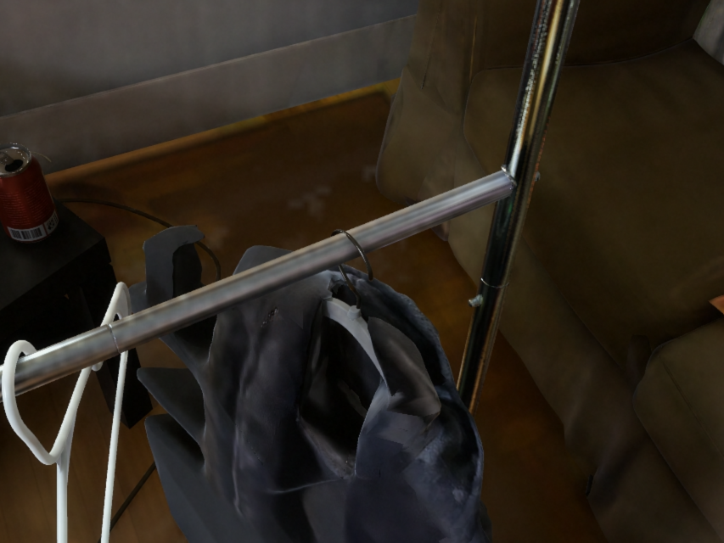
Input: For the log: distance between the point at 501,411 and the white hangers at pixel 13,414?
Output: Close to 1.08 meters.
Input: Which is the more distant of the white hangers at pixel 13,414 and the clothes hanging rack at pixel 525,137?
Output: The clothes hanging rack is the more distant one.
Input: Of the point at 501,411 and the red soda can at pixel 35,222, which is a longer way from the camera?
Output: It's the point at 501,411.
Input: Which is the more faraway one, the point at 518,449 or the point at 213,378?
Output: The point at 518,449 is the more distant one.
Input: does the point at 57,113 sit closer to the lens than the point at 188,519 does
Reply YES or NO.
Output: NO
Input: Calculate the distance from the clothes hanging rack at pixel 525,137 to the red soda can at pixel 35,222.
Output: Roughly 0.71 meters.
